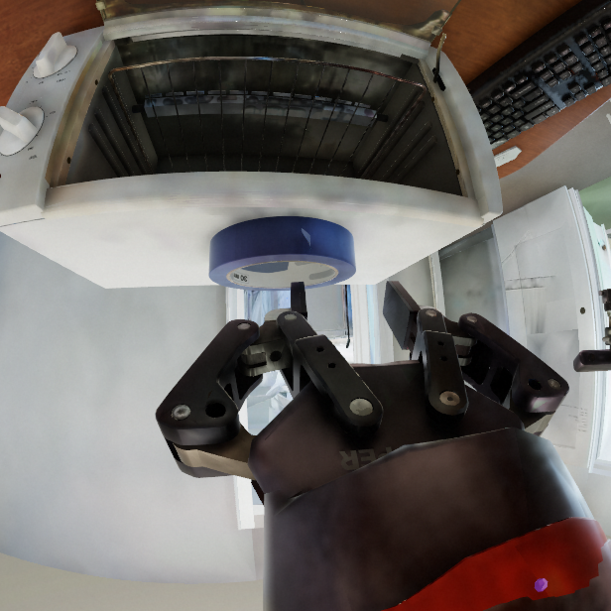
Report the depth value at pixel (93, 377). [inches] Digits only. 56.5
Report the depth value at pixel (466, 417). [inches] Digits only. 3.1
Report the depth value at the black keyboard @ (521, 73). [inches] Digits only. 8.3
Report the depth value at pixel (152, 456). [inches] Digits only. 57.4
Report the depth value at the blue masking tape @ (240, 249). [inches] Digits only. 7.1
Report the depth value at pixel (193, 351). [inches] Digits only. 63.8
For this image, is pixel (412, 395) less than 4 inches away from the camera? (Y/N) Y
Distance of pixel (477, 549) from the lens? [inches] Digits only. 1.1
